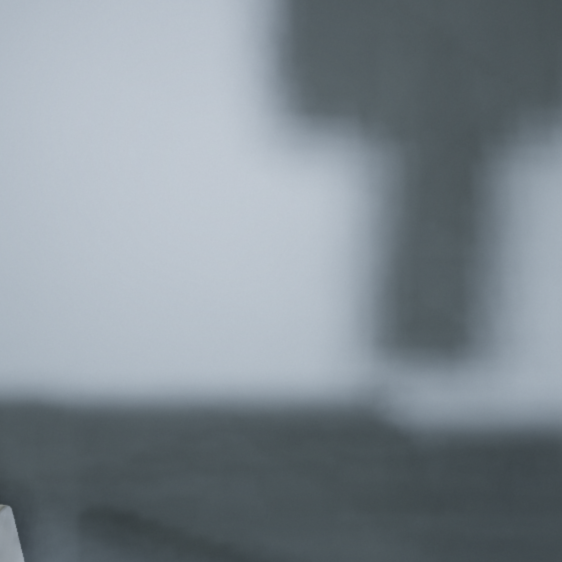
Input: Would you say point 150,457 sits under 7 cm away from the camera? Return a boolean.
Output: False
Input: how far away is point 466,384 from the camera in this shot
(in cm) A rough figure will do. Just the number.
Output: 12
Input: how far is it point 156,337 to point 466,384
(in cm) A rough figure will do. Just the number.
Output: 5
Input: Checking: how far is point 105,222 from my camera right now, in cm? A rough figure will do. Just the number.
Output: 11
Input: Point 150,457 from point 274,347, distance, in cm? A rough figure will do. Just the number.
Output: 3
Input: How far is it from point 481,293 over to point 238,329, in cm? A rough figure will do. Just the number.
Output: 4
Input: depth of point 238,329
(in cm) A rough figure will do. Just the number.
Output: 11
